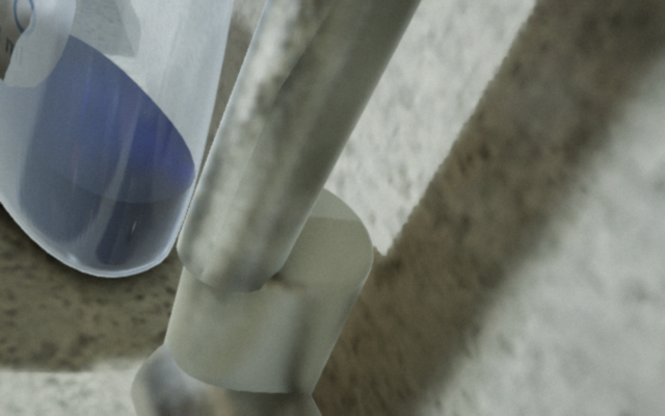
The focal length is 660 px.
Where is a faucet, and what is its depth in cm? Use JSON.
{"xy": [310, 67], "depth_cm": 11.1}
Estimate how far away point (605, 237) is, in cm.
12.9
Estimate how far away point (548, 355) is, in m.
0.141
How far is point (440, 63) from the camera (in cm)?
17.1
